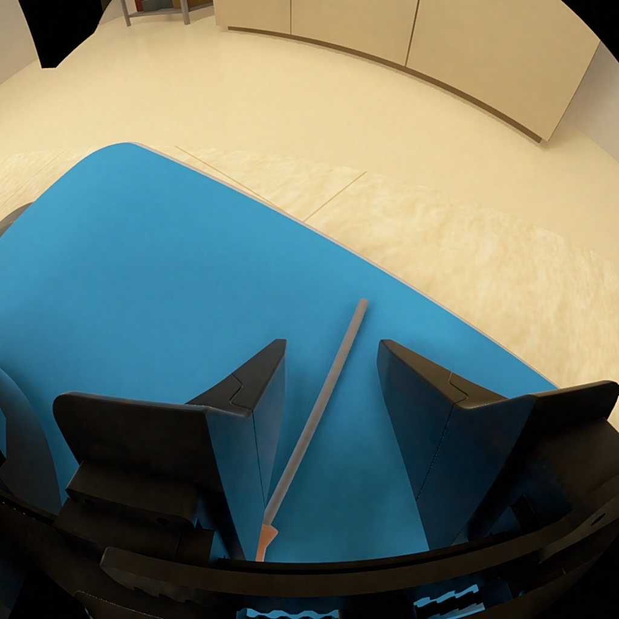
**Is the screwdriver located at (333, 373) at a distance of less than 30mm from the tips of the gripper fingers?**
Yes.

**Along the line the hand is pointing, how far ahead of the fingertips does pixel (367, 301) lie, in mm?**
30mm more.

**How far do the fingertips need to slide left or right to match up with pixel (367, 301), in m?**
0.018m right, roughly.

